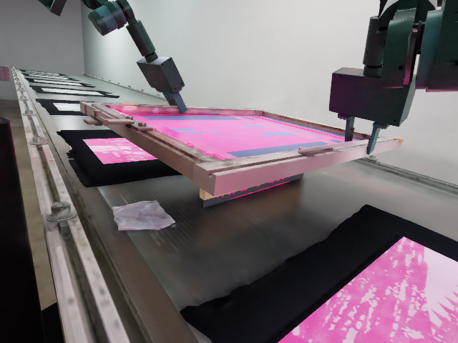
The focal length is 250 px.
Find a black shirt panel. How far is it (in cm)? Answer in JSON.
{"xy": [81, 165], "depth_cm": 74.9}
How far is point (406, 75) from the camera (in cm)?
22.9
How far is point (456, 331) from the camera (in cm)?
35.8
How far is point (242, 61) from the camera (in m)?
2.11
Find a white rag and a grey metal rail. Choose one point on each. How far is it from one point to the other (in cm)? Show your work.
White rag: pixel (147, 212), depth ≈ 54.4 cm
Grey metal rail: pixel (445, 186), depth ≈ 99.9 cm
Offset in the image plane ≈ 104.3 cm
Depth offset = 99.9 − 54.4 = 45.5 cm
Total distance = √(offset in the image plane² + depth offset²) = √(104.3² + 45.5²) = 113.8 cm
